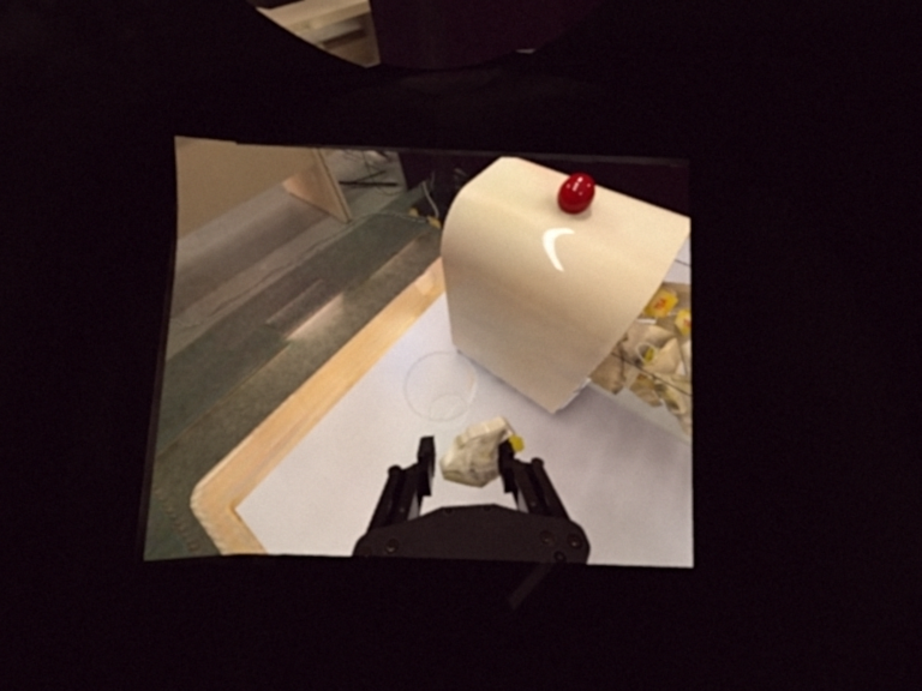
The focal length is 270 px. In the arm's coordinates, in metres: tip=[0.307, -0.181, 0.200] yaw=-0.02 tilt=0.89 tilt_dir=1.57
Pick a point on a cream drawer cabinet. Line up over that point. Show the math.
Cream drawer cabinet: at (520, 234)
Going straight down, the gripper lands at: (468, 468)
Offset right in the image ≈ 0.046 m
Offset up in the image ≈ 0.128 m
Image right, in the arm's axes = (cos(yaw), sin(yaw)) = (cos(-0.02), sin(-0.02)) = (1.000, -0.020)
Image up, in the arm's axes = (-sin(yaw), cos(yaw)) = (0.020, 1.000)
Move = offset right * image right + offset up * image up = 0.046 * (1.000, -0.020) + 0.128 * (0.020, 1.000) = (0.049, 0.127) m
Goal = tip + move = (0.307, -0.181) + (0.049, 0.127) = (0.356, -0.054) m
Distance to move = sqrt(0.049^2 + 0.127^2) = 0.136 m
Lined up before moving (within 0.02 m)? 0.136 >= 0.02, so no
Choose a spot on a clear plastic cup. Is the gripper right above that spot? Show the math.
Clear plastic cup: at (437, 379)
Going straight down, the gripper lands at: (468, 468)
Offset right in the image ≈ -0.030 m
Offset up in the image ≈ 0.092 m
Image right, in the arm's axes = (cos(yaw), sin(yaw)) = (cos(-0.02), sin(-0.02)) = (1.000, -0.020)
Image up, in the arm's axes = (-sin(yaw), cos(yaw)) = (0.020, 1.000)
Move = offset right * image right + offset up * image up = -0.030 * (1.000, -0.020) + 0.092 * (0.020, 1.000) = (-0.028, 0.093) m
Goal = tip + move = (0.307, -0.181) + (-0.028, 0.093) = (0.279, -0.088) m
Distance to move = sqrt((-0.028)^2 + 0.093^2) = 0.097 m
Lined up (within 0.02 m)? 0.097 >= 0.02, so no
